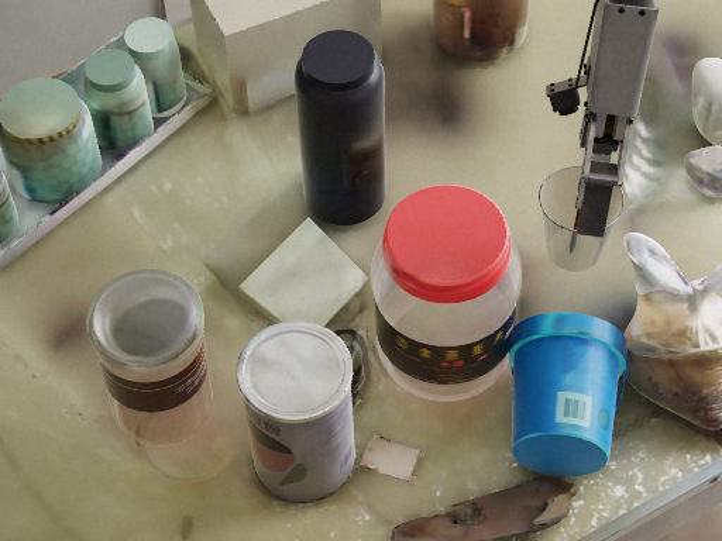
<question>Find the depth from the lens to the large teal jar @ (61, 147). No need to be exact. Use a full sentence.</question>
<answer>In camera coordinates, the large teal jar @ (61, 147) has a depth of 161 centimeters.</answer>
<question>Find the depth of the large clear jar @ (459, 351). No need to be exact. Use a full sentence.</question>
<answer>In camera coordinates, the large clear jar @ (459, 351) has a depth of 144 centimeters.</answer>
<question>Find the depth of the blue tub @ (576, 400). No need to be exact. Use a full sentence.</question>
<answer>In camera coordinates, the blue tub @ (576, 400) has a depth of 142 centimeters.</answer>
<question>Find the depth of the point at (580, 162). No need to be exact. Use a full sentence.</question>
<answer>In camera coordinates, the point at (580, 162) has a depth of 171 centimeters.</answer>
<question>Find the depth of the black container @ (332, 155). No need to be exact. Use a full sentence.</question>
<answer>In camera coordinates, the black container @ (332, 155) has a depth of 156 centimeters.</answer>
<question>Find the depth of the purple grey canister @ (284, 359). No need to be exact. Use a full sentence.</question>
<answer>In camera coordinates, the purple grey canister @ (284, 359) has a depth of 137 centimeters.</answer>
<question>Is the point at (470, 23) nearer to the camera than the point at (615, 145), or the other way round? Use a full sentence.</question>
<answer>Weighing the point at (615, 145) against the point at (470, 23) for camera distance, the nearer is the point at (615, 145).</answer>
